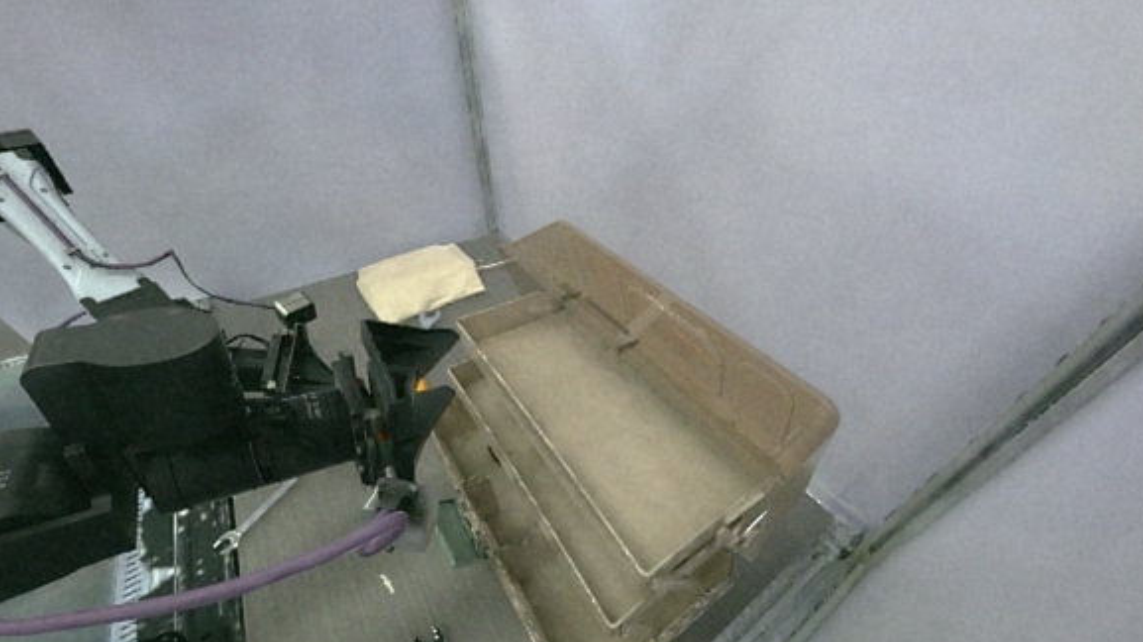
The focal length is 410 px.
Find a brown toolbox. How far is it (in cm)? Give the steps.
Position in the image: (658, 504)
Endpoints: (505, 588), (693, 307)
Span in pixels = sqrt((693 - 505)^2 + (588 - 307)^2) = 338 px
Actual span: about 34.9 cm
Depth = focal length * actual span / span in pixels = 410 * 34.9 / 338 = 42.3 cm
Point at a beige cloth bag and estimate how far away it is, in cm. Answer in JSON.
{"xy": [395, 302], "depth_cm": 95.9}
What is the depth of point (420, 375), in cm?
31.7
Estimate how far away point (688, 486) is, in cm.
41.0
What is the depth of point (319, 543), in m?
0.563
